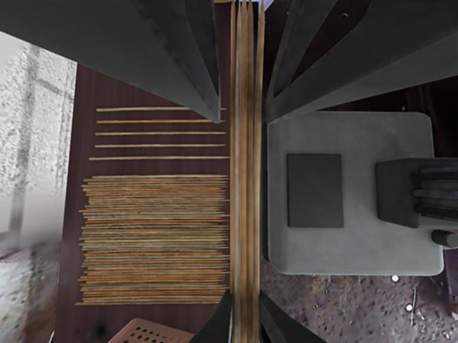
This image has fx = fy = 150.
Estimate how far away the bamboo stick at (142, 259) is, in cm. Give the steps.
True size: about 22.6 cm
Edges: (84, 260), (227, 258)
Size in pixels = sqrt((227 - 84)^2 + (260 - 258)^2) = 143 px
Distance = focal length * true size / size in pixels = 150 * 22.6 / 143 = 23.7 cm
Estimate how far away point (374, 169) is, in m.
0.420
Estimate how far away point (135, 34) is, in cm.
1.7
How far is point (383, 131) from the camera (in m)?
0.428
